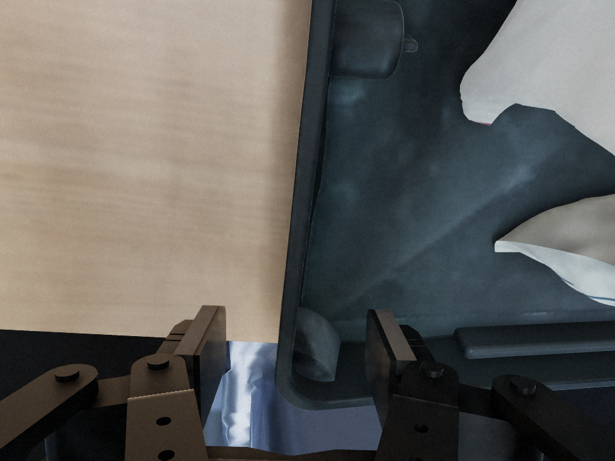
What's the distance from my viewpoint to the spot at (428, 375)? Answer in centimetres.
It's roughly 10.9 cm from the lens.
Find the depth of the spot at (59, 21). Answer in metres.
Maybe 0.129 m.
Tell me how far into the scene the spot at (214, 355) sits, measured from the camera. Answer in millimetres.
I'd estimate 137 mm.
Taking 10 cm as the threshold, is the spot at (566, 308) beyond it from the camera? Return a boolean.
true
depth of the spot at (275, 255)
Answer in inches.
The depth is 7.3 in.
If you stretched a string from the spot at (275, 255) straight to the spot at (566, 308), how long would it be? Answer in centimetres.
13.7 cm
